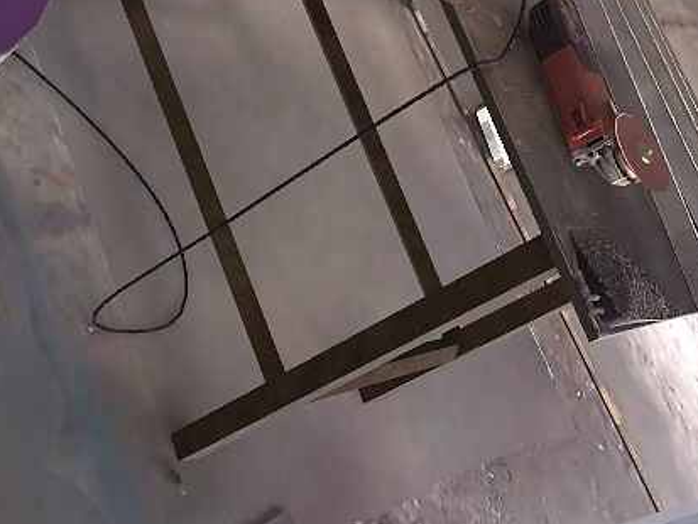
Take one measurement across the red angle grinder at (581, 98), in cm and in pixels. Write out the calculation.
Physical size ≈ 25.4 cm
Edges: (529, 14), (632, 182)
Apparent size = √((632 − 529)² + (182 − 14)²) = 197 px
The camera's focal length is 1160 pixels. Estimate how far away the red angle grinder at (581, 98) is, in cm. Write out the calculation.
Distance from the camera = focal length × physical size ÷ apparent size = 1160 × 25.4 ÷ 197 = 149.6 cm
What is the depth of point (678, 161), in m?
1.641
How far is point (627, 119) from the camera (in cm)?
139.9
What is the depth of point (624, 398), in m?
2.867
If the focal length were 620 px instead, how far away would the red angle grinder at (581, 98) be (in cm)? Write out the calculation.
Distance from the camera = focal length × physical size ÷ apparent size = 620 × 25.4 ÷ 197 = 79.9 cm
